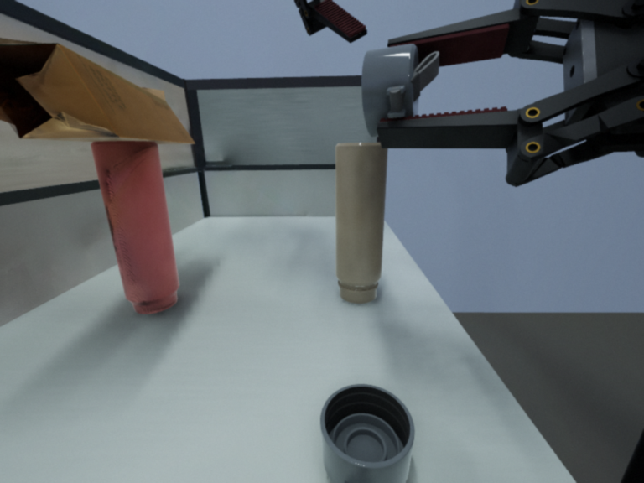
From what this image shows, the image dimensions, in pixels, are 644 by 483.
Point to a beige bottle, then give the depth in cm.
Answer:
(355, 272), 33.4 cm

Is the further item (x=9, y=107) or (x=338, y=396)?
(x=9, y=107)

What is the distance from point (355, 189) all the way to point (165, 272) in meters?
0.236

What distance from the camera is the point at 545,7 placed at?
0.517 ft

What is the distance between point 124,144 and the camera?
0.276m

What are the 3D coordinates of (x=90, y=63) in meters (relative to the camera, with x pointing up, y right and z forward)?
(0.139, -0.181, 0.226)

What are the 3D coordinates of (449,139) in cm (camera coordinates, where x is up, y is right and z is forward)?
(6.2, 7.7, 17.5)

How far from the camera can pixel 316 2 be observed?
335mm

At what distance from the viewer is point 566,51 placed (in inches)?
6.68

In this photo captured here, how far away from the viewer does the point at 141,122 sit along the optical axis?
0.270 meters

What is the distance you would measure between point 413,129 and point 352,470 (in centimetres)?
19.0

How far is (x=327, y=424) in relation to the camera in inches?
7.11

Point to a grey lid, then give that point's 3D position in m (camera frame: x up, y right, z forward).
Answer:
(385, 68), at (0.103, 0.038, 0.172)

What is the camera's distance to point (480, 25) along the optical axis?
17.4 centimetres

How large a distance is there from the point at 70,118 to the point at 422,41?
227 mm

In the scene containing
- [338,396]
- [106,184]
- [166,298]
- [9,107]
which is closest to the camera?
[338,396]

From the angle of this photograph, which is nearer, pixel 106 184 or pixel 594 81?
pixel 594 81

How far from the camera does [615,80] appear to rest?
13.6 cm

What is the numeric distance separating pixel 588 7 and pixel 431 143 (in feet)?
0.316

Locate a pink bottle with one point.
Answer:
(147, 225)
